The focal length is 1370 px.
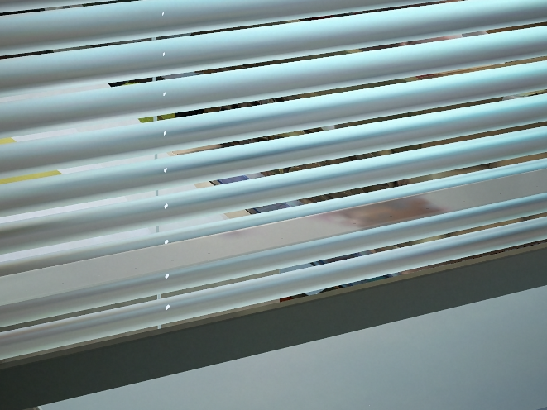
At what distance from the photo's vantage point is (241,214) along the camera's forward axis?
797 millimetres

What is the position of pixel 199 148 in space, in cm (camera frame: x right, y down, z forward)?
(-5.6, -4.3, 103.4)

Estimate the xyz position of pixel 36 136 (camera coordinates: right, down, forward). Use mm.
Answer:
(-151, -43, 871)

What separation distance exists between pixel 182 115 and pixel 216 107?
34.8cm

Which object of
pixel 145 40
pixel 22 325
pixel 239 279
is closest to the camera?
pixel 22 325

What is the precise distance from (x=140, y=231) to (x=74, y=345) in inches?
2.77

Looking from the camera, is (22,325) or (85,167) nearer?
(22,325)

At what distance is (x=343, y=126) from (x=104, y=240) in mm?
189

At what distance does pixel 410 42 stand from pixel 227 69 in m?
0.184

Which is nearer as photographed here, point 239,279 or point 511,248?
point 239,279

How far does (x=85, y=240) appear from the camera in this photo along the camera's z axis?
72.3 cm

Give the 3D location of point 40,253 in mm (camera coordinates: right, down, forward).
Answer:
(-121, 25, 708)

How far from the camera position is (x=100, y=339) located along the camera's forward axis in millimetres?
736

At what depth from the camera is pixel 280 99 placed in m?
0.912

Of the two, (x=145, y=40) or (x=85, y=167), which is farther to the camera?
(x=145, y=40)

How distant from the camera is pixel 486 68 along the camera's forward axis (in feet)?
2.605

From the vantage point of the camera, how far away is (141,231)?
0.734 m

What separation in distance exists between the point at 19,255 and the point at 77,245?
0.031 m

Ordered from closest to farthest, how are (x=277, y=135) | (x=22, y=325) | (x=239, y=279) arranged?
(x=22, y=325), (x=239, y=279), (x=277, y=135)

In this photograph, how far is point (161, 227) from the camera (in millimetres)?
746

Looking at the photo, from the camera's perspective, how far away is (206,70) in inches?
40.31

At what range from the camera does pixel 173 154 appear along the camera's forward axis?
2.903ft

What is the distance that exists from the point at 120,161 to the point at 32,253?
139mm
